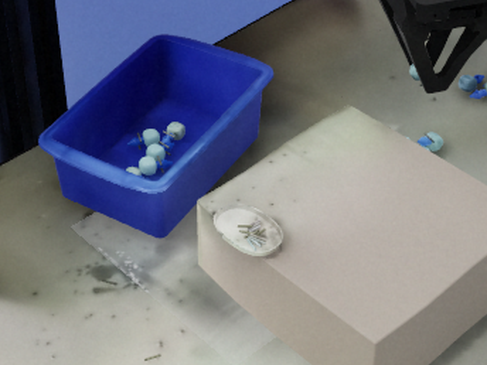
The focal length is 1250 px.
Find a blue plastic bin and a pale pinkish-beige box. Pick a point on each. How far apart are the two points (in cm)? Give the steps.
Blue plastic bin: pixel (181, 94), depth ≈ 92.9 cm
Pale pinkish-beige box: pixel (409, 258), depth ≈ 71.6 cm
Gap in the image plane ≈ 14.9 cm
Depth gap = 92.9 − 71.6 = 21.3 cm
Straight-line distance = √(gap in the image plane² + depth gap²) = √(14.9² + 21.3²) = 26.0 cm
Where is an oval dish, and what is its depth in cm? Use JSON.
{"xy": [234, 211], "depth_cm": 75.4}
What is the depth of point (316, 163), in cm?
78.7
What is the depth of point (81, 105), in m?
0.855
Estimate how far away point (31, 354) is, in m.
0.755
